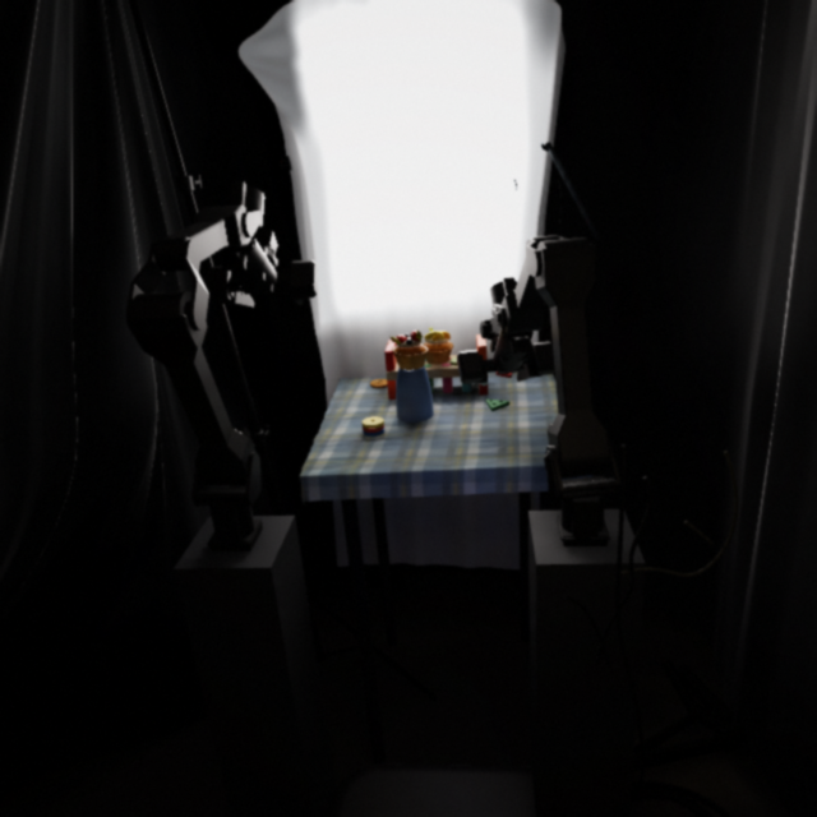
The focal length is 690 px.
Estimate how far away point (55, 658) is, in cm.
143.8
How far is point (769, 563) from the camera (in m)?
1.33
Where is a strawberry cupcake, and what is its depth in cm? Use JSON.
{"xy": [406, 350], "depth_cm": 134.7}
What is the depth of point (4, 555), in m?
1.00
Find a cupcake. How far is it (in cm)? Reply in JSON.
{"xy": [437, 337], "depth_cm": 149.5}
